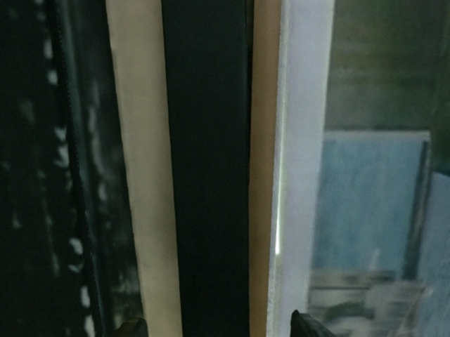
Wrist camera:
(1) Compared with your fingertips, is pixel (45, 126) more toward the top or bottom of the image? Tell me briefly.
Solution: Pixel (45, 126) is closer to the top edge than the fingertips.
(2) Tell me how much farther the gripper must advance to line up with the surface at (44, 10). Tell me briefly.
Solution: Something like 6.2 cm.
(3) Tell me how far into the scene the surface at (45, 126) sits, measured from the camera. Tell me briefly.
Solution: Roughly 15.6 cm from the viewpoint.
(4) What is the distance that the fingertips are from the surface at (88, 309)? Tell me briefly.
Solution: roughly 6.3 cm
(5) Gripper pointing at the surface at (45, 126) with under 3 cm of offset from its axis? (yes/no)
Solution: No.
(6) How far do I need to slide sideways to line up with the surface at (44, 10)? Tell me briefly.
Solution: Roughly 4.9 cm left.
